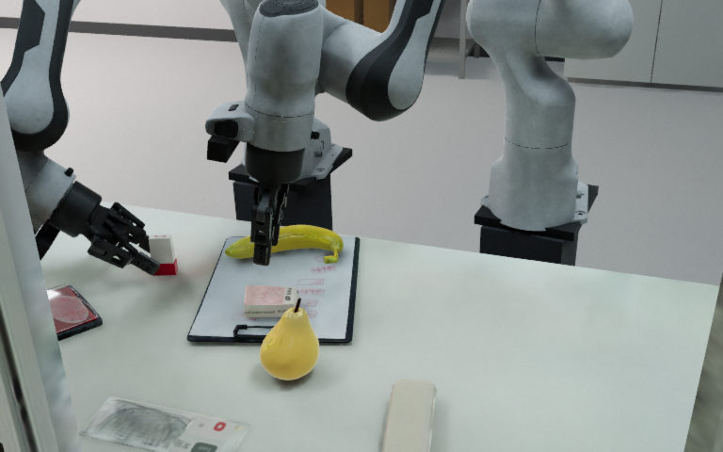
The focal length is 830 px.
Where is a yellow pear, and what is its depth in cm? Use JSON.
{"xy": [297, 332], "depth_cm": 101.3}
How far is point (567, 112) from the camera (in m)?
1.308
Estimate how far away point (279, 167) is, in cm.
103.7
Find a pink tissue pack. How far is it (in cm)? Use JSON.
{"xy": [273, 298], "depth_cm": 115.4}
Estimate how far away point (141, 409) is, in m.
0.989
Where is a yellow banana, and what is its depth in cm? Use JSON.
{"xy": [320, 238], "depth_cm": 132.3}
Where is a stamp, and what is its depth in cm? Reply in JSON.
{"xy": [160, 245], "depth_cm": 126.4}
